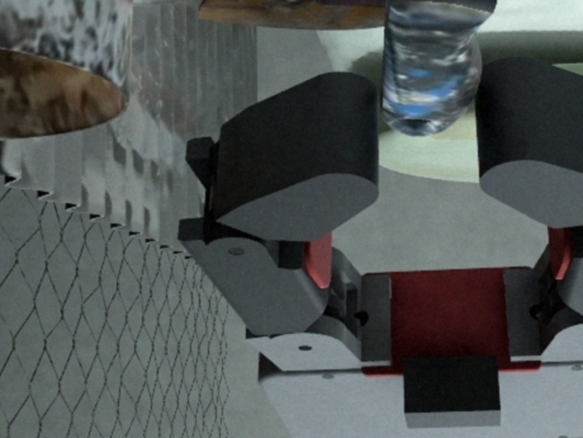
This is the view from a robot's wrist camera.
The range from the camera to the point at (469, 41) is 11.0 inches.
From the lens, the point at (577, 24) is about 53.2 inches away.
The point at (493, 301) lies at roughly 18.4 inches from the camera.
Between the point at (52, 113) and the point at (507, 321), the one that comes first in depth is the point at (507, 321).
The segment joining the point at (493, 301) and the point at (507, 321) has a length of 0.5 inches.
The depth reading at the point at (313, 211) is 13.4 inches.
